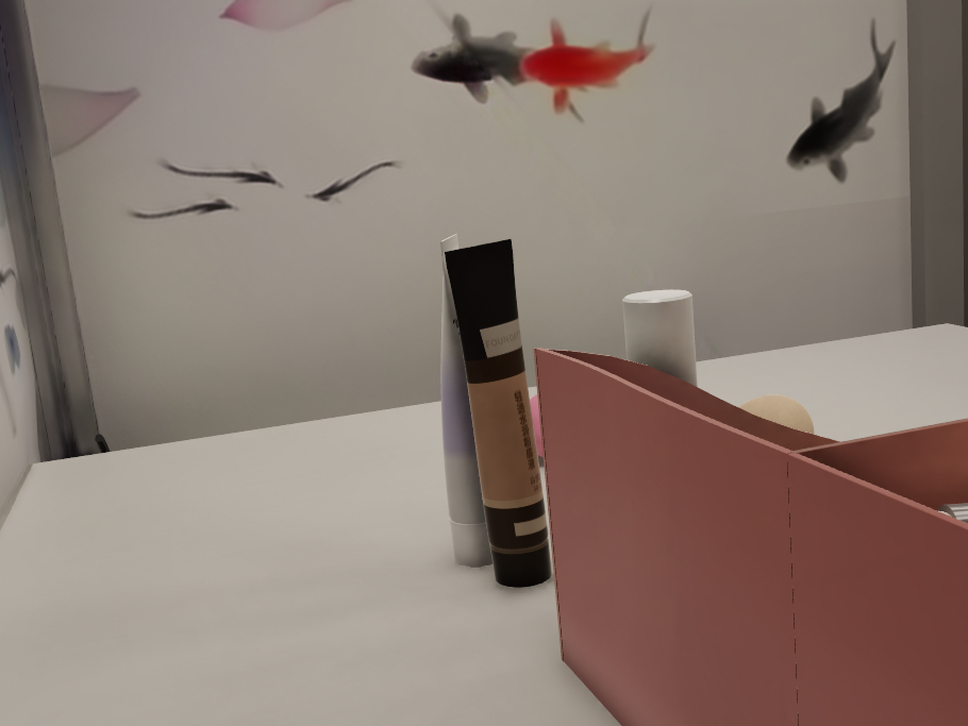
I'm curious how long the foundation tube at pixel (x=504, y=503) is. Measure in m.

0.123 meters.

I'd like the distance from the camera to the foundation tube at pixel (x=504, y=503). Measure in m.

0.469 meters.

